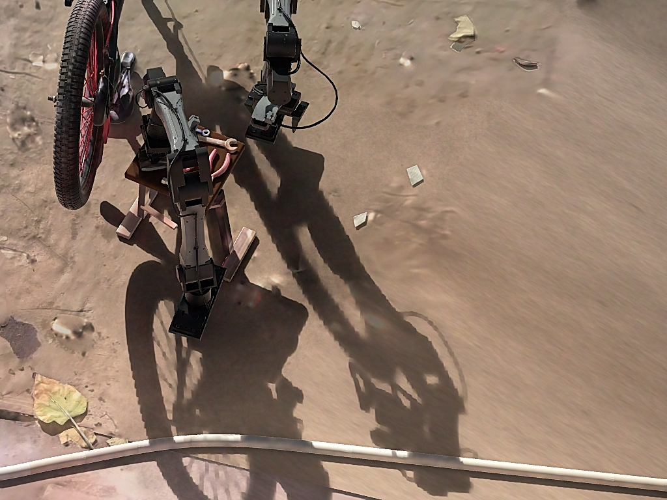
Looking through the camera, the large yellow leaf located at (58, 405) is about 3.23 metres away.
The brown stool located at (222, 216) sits 3.40 metres from the camera.
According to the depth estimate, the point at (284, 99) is 3.15 metres from the camera.
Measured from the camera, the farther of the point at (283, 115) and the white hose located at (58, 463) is the point at (283, 115).
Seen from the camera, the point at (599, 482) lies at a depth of 3.24 metres.
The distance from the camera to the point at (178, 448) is 3.18 metres.
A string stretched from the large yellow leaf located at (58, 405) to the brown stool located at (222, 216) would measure 0.62 metres.
